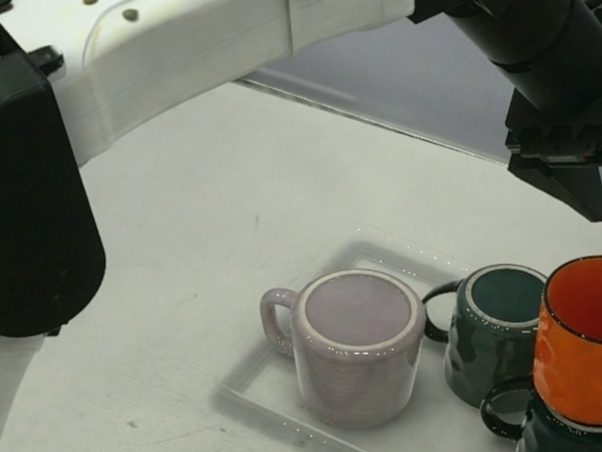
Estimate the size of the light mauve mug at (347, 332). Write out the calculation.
True span ~ 12.5 cm
Edges: (330, 272), (373, 424)
Apparent span = sqrt((373 - 330)**2 + (424 - 272)**2) = 158 px
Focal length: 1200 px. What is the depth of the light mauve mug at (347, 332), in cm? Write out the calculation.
Depth = focal length * true span / apparent span = 1200 * 12.5 / 158 = 94.9 cm
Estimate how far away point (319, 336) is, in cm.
89.7
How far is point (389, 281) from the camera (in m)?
0.946
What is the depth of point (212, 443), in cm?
93.8
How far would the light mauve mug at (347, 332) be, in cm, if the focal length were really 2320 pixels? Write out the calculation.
Depth = focal length * true span / apparent span = 2320 * 12.5 / 158 = 183.5 cm
